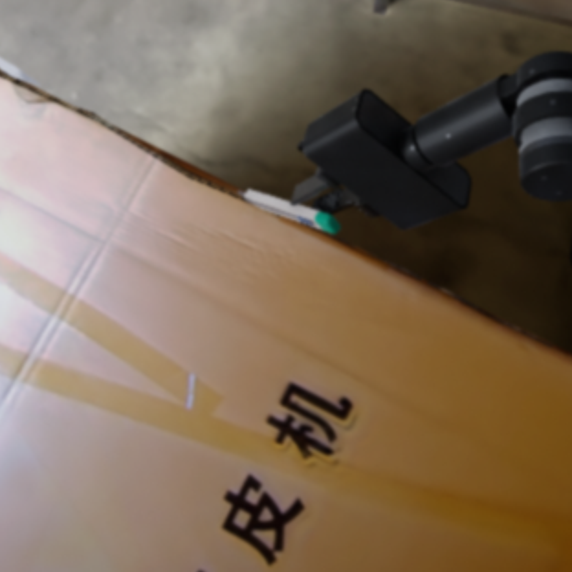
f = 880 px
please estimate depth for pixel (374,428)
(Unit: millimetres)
approx. 923 millimeters

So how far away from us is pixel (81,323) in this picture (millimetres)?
approx. 943 millimeters

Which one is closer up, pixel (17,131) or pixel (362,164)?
pixel (362,164)

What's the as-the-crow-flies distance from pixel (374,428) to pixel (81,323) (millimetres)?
approx. 326 millimeters

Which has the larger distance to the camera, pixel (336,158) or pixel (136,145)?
pixel (136,145)

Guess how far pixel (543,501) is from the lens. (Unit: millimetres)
approx. 910 millimeters

